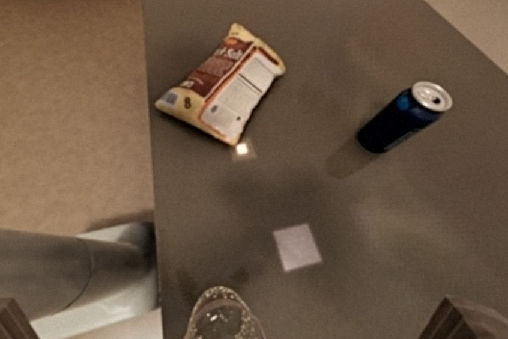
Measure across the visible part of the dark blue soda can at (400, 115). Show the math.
True size ≈ 6.6 cm
Edge pixels: (391, 100), (413, 135)
Size in the image = √((413 − 391)² + (135 − 100)²) = 41 px
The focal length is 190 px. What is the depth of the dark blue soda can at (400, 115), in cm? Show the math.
Depth = focal length × true size ÷ size in the image = 190 × 6.6 ÷ 41 = 30.6 cm
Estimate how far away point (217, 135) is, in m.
0.349
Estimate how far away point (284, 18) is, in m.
0.563
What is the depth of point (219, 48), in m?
0.419
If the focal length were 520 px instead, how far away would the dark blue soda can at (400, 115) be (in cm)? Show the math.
Depth = focal length × true size ÷ size in the image = 520 × 6.6 ÷ 41 = 83.7 cm
